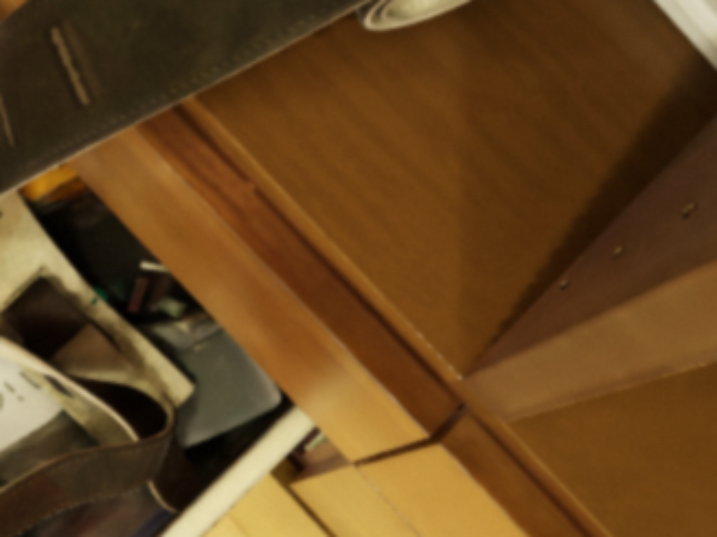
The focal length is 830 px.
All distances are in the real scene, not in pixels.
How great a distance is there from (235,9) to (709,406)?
0.200 metres

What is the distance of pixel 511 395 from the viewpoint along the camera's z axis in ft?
0.784

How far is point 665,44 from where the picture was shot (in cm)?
31.7

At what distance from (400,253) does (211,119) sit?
0.246ft

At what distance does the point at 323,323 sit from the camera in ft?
0.879

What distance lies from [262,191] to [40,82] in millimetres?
81

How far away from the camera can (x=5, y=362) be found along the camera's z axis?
0.398 metres

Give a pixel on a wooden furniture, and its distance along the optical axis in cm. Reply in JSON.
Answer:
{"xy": [365, 356], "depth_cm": 26.8}

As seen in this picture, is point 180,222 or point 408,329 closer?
point 408,329

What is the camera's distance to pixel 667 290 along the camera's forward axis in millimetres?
155

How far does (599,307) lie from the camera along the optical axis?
18.1 cm

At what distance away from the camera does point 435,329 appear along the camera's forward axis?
0.263 m

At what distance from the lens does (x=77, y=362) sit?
400mm

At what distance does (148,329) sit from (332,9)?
0.235 metres

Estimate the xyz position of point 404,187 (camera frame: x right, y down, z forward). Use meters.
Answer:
(0.015, -0.027, 0.275)

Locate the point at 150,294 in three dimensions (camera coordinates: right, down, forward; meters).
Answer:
(-0.110, 0.014, 0.435)
